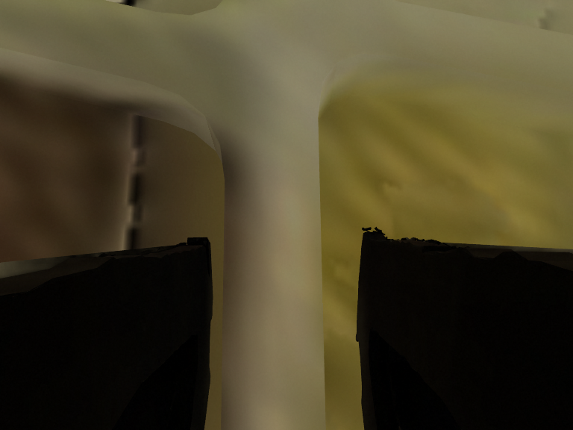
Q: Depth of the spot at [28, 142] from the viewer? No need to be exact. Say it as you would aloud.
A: nine centimetres
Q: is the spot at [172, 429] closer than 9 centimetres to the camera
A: yes
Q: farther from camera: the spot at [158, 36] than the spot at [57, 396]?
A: yes
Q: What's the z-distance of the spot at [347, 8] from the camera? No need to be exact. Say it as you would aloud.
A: eight centimetres
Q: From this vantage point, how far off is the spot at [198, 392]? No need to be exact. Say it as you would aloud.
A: six centimetres
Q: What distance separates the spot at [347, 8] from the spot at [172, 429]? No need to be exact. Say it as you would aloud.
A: six centimetres
